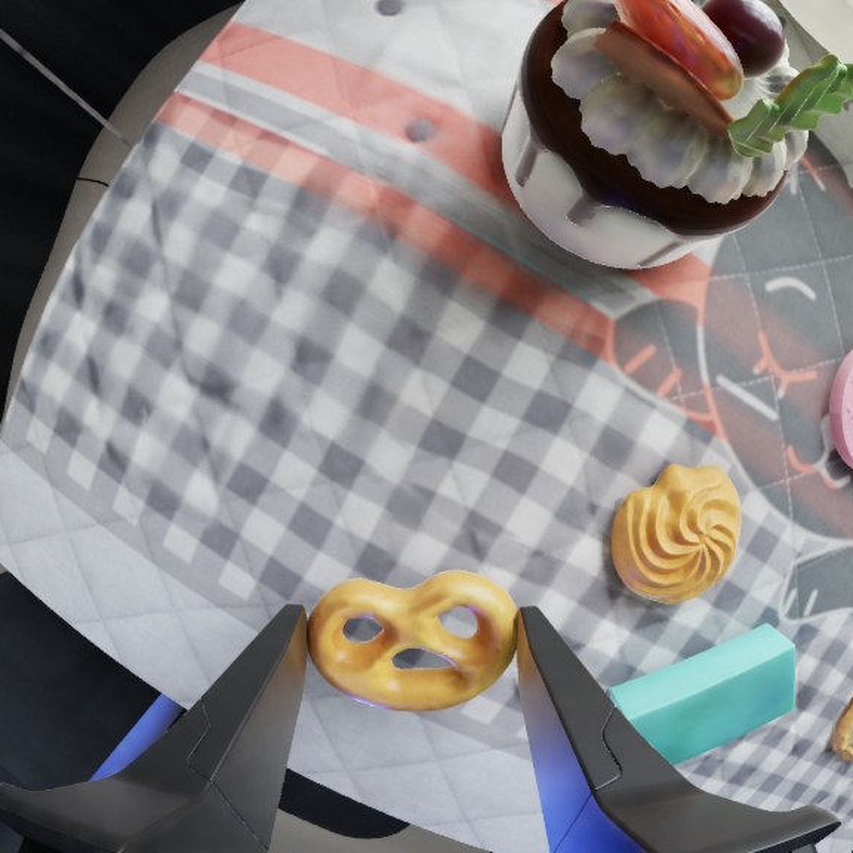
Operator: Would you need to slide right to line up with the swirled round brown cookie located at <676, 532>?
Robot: yep
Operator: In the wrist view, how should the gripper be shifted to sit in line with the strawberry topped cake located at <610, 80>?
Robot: 3.8 cm to the right and 11.2 cm up
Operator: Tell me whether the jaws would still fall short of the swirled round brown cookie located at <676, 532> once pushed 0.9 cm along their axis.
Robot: yep
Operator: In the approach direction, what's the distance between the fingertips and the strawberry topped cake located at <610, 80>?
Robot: 1.7 cm
